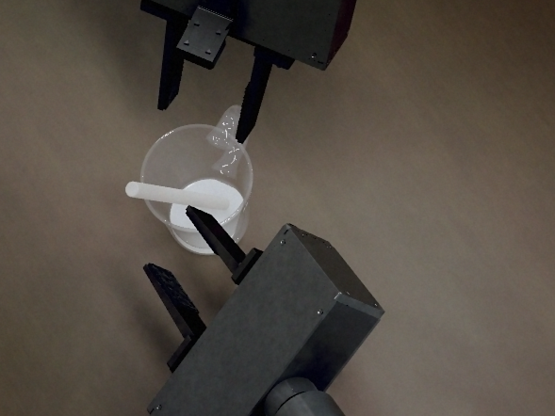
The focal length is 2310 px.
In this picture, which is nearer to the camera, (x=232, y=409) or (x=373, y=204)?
(x=232, y=409)

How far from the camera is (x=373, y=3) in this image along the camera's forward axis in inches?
72.80

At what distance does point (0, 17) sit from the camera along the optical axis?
6.121ft

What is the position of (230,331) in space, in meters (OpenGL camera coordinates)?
(-0.031, -0.082, -1.536)

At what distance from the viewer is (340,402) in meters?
1.756

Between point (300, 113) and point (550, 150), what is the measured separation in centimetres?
19.9

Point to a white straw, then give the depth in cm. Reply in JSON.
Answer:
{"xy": [211, 203], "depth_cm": 176.7}

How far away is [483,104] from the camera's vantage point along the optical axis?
1819 mm

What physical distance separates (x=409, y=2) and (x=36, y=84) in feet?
1.001

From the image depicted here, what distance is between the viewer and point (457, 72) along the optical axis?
5.997 feet

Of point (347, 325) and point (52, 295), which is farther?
point (52, 295)

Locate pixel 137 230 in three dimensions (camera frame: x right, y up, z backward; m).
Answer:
(-0.110, -0.017, -1.806)

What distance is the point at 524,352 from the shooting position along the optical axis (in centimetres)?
175.9

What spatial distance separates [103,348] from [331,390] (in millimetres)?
179

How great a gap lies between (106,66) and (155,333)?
22.5cm

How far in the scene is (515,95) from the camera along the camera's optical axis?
1.819 metres

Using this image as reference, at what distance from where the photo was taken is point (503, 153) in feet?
5.925
